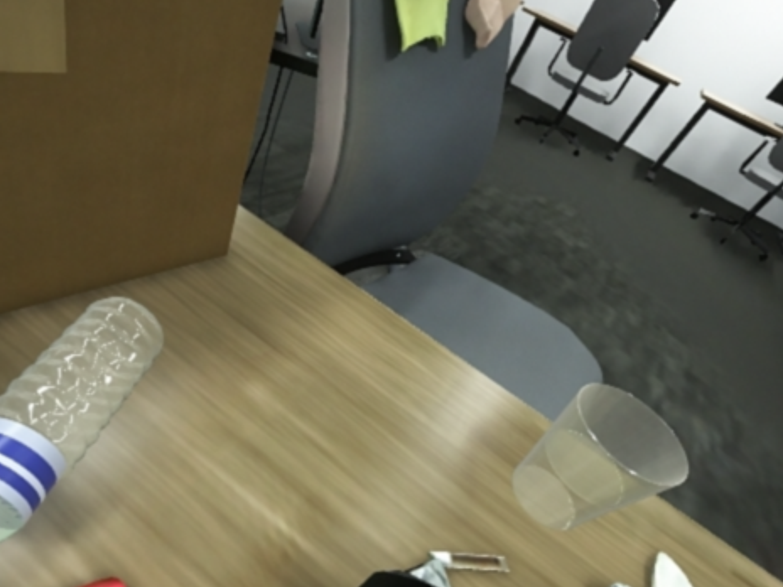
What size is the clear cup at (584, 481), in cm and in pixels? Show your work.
Physical size ≈ 12.5 cm
Edge pixels: (542, 524), (654, 412)
Apparent size = √((654 - 542)² + (524 - 412)²) = 158 px
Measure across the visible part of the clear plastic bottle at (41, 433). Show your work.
Physical size ≈ 5.4 cm
Edge pixels: (1, 396), (74, 464)
Apparent size = √((74 - 1)² + (464 - 396)²) = 100 px
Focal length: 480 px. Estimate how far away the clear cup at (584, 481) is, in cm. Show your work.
Depth = focal length · physical size / apparent size = 480 · 12.5 / 158 = 38.0 cm
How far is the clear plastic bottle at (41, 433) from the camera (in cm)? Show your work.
Depth = focal length · physical size / apparent size = 480 · 5.4 / 100 = 25.9 cm
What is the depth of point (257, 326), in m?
0.450
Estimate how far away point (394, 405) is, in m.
0.439
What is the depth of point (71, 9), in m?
0.264
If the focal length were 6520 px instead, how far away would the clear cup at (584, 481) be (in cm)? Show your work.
Depth = focal length · physical size / apparent size = 6520 · 12.5 / 158 = 515.8 cm
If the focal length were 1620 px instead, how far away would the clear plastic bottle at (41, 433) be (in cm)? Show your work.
Depth = focal length · physical size / apparent size = 1620 · 5.4 / 100 = 87.5 cm
